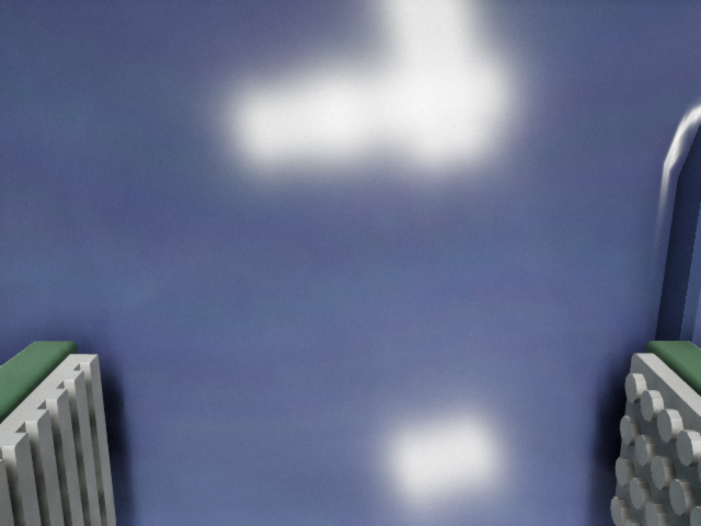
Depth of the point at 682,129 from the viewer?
7.6 cm
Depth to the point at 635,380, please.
7.2 cm
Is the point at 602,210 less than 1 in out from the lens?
No
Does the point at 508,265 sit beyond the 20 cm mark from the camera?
No
